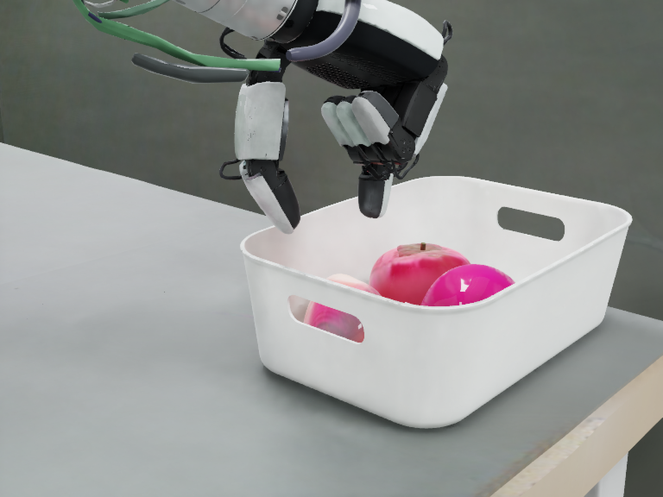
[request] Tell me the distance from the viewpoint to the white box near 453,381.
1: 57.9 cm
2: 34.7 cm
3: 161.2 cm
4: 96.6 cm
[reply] 1
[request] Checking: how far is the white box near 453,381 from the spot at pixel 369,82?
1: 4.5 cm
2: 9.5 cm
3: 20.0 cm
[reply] 3
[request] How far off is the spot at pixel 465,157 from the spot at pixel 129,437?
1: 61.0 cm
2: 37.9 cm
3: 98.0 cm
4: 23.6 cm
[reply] 1
